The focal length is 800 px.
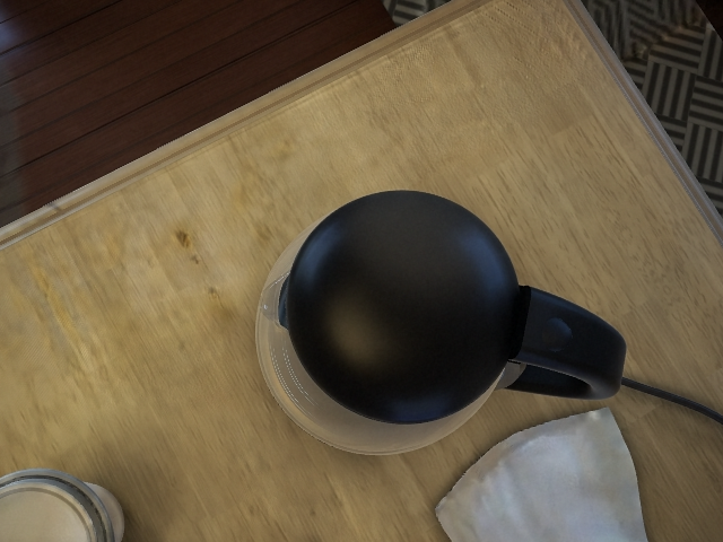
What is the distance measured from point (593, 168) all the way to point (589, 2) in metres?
1.17

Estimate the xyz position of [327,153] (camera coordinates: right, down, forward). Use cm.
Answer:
(-2.6, -9.1, 61.2)

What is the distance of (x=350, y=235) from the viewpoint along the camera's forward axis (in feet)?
1.24

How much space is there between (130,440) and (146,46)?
1178mm

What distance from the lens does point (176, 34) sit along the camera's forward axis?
1572 millimetres

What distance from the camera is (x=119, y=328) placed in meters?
0.57

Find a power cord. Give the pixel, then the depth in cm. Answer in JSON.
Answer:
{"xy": [705, 409], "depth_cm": 58.8}

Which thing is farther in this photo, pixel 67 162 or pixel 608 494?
pixel 67 162

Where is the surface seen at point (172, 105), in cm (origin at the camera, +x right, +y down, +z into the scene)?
(-36.9, -32.2, 154.5)

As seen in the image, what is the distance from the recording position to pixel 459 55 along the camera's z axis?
2.089ft

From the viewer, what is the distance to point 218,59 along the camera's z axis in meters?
1.57

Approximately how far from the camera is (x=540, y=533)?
55.7 centimetres

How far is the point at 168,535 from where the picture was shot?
21.67 inches

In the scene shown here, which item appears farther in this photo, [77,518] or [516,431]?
[516,431]

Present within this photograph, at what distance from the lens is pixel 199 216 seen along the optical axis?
1.947 ft

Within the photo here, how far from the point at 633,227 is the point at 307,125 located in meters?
0.26

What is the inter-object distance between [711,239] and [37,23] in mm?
1373

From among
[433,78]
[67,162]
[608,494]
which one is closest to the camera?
[608,494]
